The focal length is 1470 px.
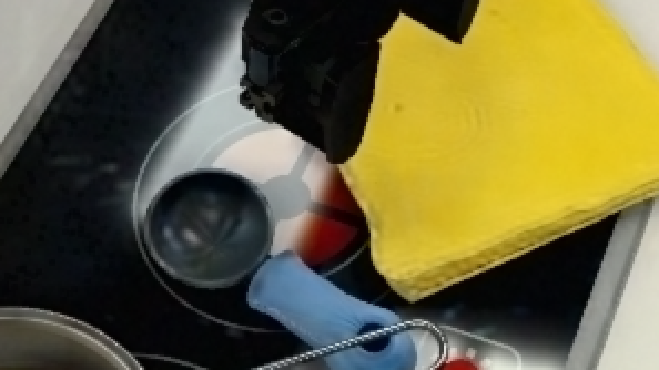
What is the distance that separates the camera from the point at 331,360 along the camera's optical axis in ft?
1.33

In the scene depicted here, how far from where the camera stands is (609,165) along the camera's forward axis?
44.1 centimetres

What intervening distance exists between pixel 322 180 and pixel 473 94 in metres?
0.06

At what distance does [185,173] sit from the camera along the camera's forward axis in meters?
0.44

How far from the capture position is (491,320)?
1.395 feet

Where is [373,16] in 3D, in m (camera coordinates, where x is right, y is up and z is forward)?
(0.010, 0.038, 0.335)

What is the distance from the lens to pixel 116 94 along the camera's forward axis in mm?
475

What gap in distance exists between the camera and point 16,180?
1.506ft

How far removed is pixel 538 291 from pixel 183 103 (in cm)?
12.9

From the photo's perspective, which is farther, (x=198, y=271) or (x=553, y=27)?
(x=553, y=27)

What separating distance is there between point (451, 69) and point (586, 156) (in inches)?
2.09

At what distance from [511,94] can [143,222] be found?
0.12 metres

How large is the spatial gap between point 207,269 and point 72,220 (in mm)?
47

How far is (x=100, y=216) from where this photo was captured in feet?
1.48

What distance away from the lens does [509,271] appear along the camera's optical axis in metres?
0.43

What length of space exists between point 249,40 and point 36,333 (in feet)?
0.41

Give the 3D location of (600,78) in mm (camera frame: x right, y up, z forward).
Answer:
(85, 34, 460)

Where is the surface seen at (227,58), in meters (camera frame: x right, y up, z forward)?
(-0.033, 0.041, 0.480)

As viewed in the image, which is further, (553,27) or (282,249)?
(553,27)

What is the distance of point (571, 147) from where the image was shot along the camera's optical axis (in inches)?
17.56
